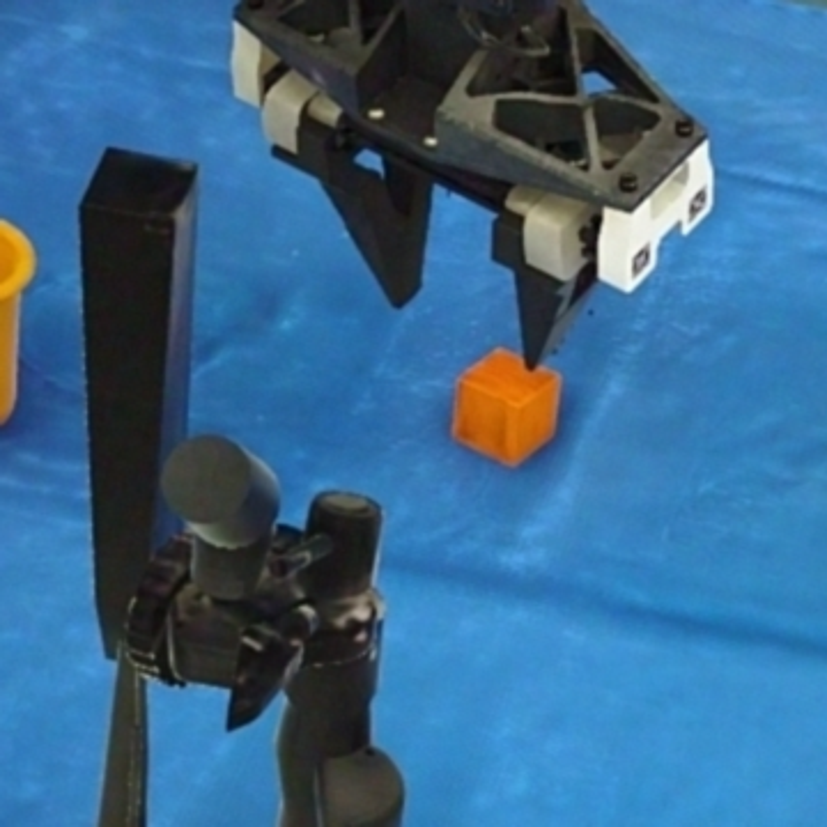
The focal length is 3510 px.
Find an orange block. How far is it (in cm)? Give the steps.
Position in the image: (499, 423)
Endpoints: (457, 385), (553, 428)
Size in pixels = √((553 - 457)² + (428 - 385)²) = 105 px
Real size ≈ 3.7 cm
Depth = focal length × real size / size in pixels = 3510 × 3.7 / 105 = 123.7 cm
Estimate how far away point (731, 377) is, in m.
1.229
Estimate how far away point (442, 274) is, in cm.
126.0
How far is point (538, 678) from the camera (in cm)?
107.8
